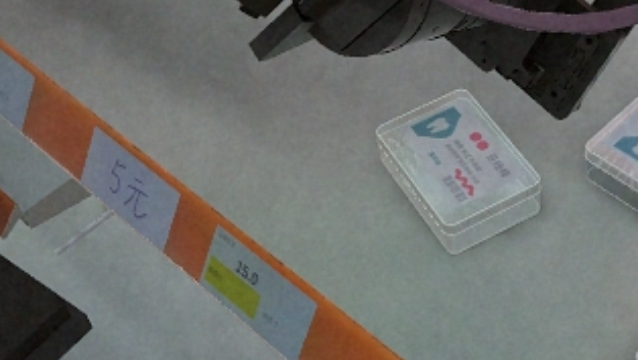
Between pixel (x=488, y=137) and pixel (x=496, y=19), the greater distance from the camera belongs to pixel (x=488, y=137).
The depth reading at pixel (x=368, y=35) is 42.3 cm.
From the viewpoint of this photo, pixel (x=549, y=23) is 37.0 cm away.
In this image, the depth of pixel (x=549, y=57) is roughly 51.7 cm.
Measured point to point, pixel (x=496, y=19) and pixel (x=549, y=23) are 1.8 cm apart.
